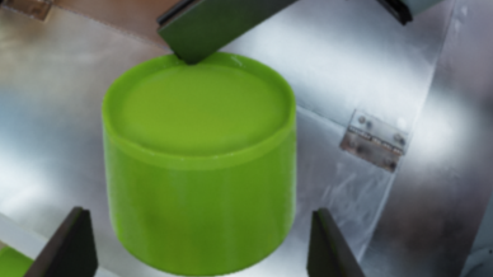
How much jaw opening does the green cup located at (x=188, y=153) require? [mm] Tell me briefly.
About 90 mm, judging by the image.
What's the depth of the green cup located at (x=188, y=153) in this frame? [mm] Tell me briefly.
Depth: 183 mm.
